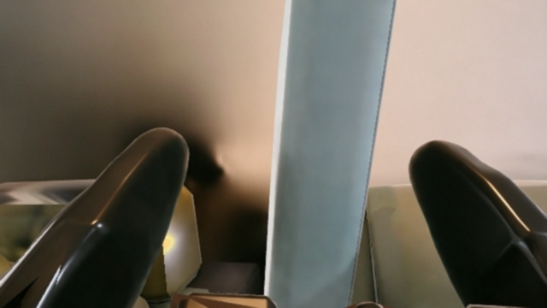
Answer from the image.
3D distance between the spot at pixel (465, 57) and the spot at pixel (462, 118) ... 165 millimetres
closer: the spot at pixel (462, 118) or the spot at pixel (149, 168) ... The spot at pixel (149, 168)
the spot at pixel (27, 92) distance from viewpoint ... 1165 millimetres
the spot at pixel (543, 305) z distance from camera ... 53 millimetres
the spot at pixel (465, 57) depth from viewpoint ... 804 millimetres
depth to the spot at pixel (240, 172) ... 1009 millimetres
